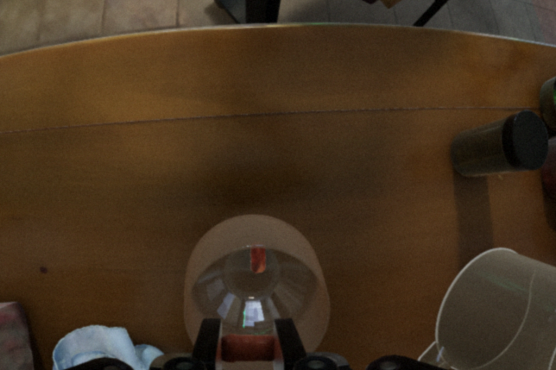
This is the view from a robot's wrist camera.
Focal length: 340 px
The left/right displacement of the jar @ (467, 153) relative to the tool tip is 183 millimetres to the right.
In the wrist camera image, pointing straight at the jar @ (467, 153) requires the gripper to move up.
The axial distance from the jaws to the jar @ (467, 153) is 114 millimetres.
